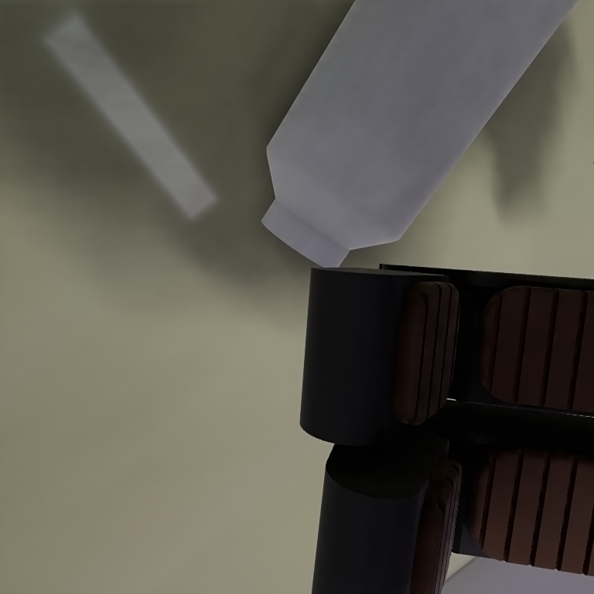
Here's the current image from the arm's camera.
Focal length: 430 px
Operator: Find the depth of the surface at (x=209, y=128).
[a] 34 millimeters
[b] 124 millimeters
[c] 65 millimeters
Robot: b
Operator: Find the depth of the white cylinder at (x=442, y=79).
[a] 252 millimeters
[b] 92 millimeters
[c] 417 millimeters
[d] 153 millimeters
Robot: b
Operator: Find the depth of the surface at (x=172, y=112).
[a] 208 millimeters
[b] 364 millimeters
[c] 119 millimeters
[d] 68 millimeters
Robot: c
Operator: Find the depth of the surface at (x=14, y=545).
[a] 102 millimeters
[b] 159 millimeters
[c] 248 millimeters
[d] 66 millimeters
Robot: b
Operator: Find the depth of the surface at (x=301, y=559).
[a] 220 millimeters
[b] 83 millimeters
[c] 358 millimeters
[d] 135 millimeters
Robot: a
Operator: Find the depth of the surface at (x=290, y=212).
[a] 51 millimeters
[b] 111 millimeters
Robot: b
Operator: Please tell me the depth of the surface at (x=175, y=380) as seen from the camera.
[a] 747 millimeters
[b] 261 millimeters
[c] 154 millimeters
[d] 441 millimeters
Robot: c
Operator: Estimate, in the real 3D scene, the distance from the white cylinder at (x=442, y=79) to the surface at (x=209, y=128).
[a] 39 millimeters
[b] 65 millimeters
Robot: b
